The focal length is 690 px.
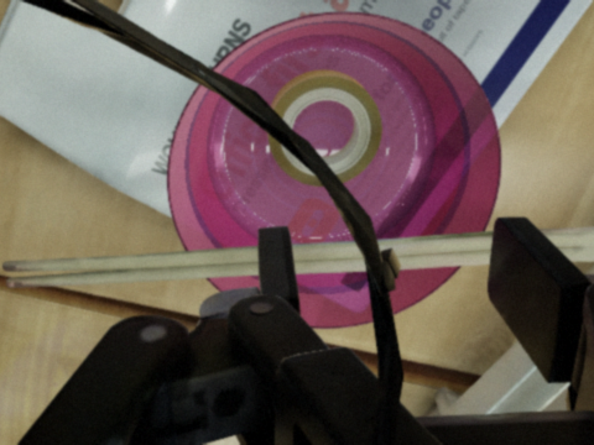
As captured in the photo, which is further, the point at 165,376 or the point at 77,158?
the point at 77,158

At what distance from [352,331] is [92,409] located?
275mm

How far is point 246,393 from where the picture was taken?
11.8 cm

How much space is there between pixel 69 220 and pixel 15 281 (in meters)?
0.079

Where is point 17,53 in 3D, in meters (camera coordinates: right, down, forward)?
(-0.116, -0.071, 0.283)

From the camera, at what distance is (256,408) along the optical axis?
120 millimetres

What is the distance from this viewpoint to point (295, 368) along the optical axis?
94mm

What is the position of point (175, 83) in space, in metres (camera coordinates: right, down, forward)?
(-0.049, -0.056, 0.278)

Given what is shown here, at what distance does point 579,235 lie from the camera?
261 mm

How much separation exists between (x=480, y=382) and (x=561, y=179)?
107 mm

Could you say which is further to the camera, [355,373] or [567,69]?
[567,69]

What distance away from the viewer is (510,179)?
1.100ft

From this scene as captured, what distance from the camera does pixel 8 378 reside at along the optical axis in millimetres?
356

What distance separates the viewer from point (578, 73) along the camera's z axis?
1.043ft

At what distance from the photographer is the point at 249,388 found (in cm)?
11.8

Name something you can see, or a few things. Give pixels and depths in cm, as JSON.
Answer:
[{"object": "wooden chopsticks", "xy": [236, 266], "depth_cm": 25.4}]

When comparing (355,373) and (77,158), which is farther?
(77,158)

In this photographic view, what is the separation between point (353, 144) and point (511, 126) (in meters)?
0.089
